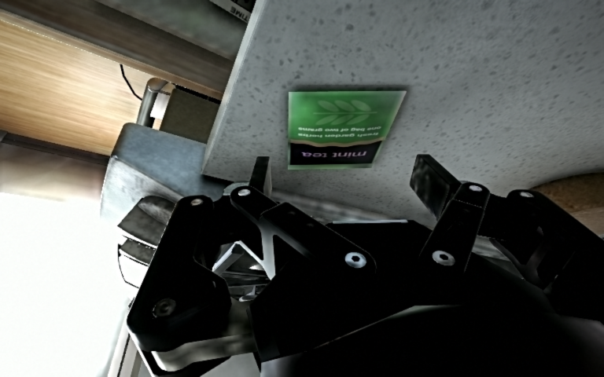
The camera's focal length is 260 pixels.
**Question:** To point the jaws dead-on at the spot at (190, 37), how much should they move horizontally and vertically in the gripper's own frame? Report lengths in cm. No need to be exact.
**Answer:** 11 left, 7 up

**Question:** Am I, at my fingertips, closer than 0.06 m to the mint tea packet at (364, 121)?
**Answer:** yes

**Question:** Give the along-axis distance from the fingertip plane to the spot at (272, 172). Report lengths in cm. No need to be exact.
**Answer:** 5

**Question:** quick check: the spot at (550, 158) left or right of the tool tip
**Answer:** right

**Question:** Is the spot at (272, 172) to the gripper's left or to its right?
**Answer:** left

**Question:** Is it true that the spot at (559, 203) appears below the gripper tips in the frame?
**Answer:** yes

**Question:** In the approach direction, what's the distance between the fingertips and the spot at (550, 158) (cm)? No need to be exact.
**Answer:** 3

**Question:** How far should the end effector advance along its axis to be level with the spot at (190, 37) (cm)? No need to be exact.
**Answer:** 12

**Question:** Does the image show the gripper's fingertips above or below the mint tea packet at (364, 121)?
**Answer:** below

